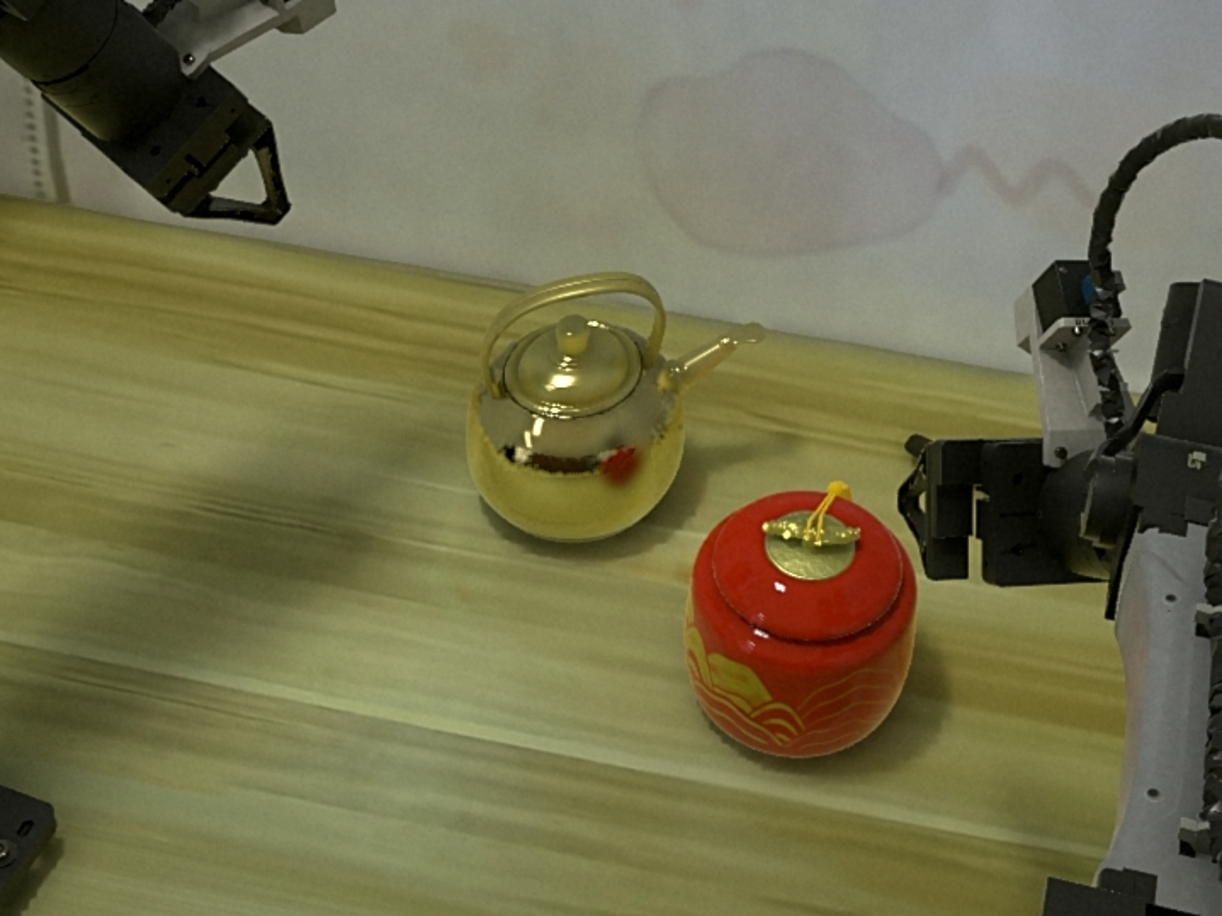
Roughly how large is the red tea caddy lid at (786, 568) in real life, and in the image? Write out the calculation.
Physical span ≈ 10.0 cm
Edges: (717, 582), (897, 547)
Apparent span = sqrt((897 - 717)^2 + (582 - 547)^2) = 183 px
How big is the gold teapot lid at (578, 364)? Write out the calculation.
Physical span ≈ 8.0 cm
Edges: (515, 397), (630, 339)
Apparent span = sqrt((630 - 515)^2 + (397 - 339)^2) = 129 px
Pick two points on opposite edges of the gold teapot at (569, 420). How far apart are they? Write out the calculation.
Physical span ≈ 16.7 cm
Edges: (506, 519), (654, 289)
Apparent span = sqrt((654 - 506)^2 + (519 - 289)^2) = 274 px
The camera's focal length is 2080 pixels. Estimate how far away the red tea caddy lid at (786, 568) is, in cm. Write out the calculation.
Distance = focal length * physical span / apparent span = 2080 * 10.0 / 183 = 113.7 cm
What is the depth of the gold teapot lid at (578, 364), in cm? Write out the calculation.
Distance = focal length * physical span / apparent span = 2080 * 8.0 / 129 = 129.0 cm
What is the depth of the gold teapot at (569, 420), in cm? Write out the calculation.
Distance = focal length * physical span / apparent span = 2080 * 16.7 / 274 = 126.8 cm
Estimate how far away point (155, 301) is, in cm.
137.9
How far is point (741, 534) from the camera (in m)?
1.122
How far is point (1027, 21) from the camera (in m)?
1.221
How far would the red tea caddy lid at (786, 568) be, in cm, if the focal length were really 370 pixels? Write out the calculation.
Distance = focal length * physical span / apparent span = 370 * 10.0 / 183 = 20.2 cm
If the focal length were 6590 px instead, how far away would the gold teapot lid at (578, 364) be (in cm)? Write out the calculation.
Distance = focal length * physical span / apparent span = 6590 * 8.0 / 129 = 408.7 cm
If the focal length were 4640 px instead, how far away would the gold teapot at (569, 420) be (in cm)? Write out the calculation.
Distance = focal length * physical span / apparent span = 4640 * 16.7 / 274 = 282.8 cm
